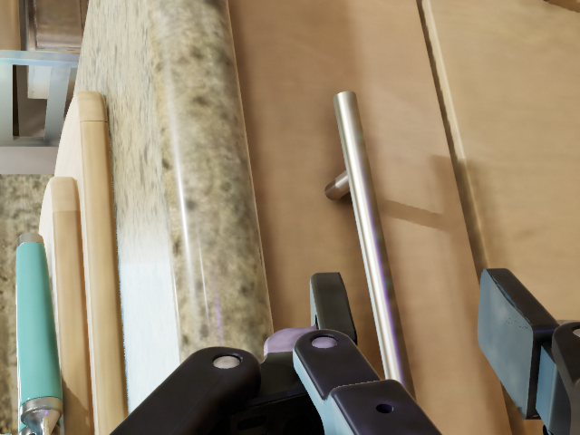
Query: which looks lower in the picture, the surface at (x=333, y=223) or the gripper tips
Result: the gripper tips
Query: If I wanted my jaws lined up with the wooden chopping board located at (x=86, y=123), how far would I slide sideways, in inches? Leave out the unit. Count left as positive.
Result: 5.6
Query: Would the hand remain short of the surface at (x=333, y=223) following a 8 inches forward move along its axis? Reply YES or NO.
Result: NO
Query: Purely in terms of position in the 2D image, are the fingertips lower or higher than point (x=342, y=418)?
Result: higher
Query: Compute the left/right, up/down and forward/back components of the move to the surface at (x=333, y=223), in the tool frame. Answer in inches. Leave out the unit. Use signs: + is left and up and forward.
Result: 0.3, -0.8, 5.3
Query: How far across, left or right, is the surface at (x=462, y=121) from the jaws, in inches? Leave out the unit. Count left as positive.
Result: -2.6
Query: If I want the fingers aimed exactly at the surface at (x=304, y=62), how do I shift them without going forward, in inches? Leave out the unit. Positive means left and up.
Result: 0.8, 2.0
